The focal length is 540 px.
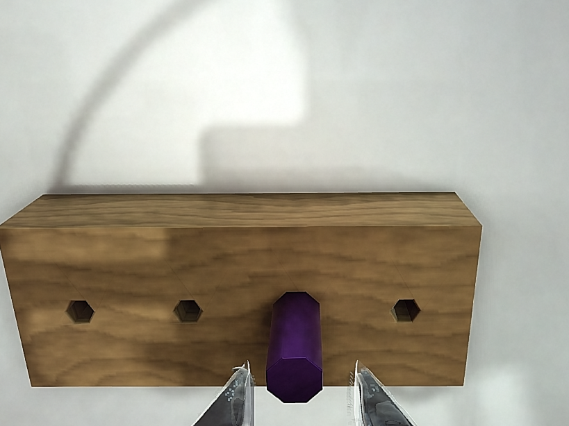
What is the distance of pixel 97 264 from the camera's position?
0.418 ft

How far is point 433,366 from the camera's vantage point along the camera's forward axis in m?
0.134

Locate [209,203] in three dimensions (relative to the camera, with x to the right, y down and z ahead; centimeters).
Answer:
(-1.9, -0.2, 13.8)

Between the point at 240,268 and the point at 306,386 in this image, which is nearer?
the point at 306,386

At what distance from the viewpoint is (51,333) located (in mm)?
134

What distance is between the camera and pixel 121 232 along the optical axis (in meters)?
0.124

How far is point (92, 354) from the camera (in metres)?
0.136

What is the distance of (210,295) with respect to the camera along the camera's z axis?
0.129 meters

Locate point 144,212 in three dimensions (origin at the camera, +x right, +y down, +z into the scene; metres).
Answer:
(-0.034, 0.000, 0.133)

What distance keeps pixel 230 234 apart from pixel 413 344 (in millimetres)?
52

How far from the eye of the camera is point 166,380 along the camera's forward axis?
5.44 inches

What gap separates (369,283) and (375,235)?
0.040 ft

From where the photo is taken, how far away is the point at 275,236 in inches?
4.86

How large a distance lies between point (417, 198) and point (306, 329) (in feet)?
0.158

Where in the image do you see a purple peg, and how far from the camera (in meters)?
(298,362), 0.104 meters
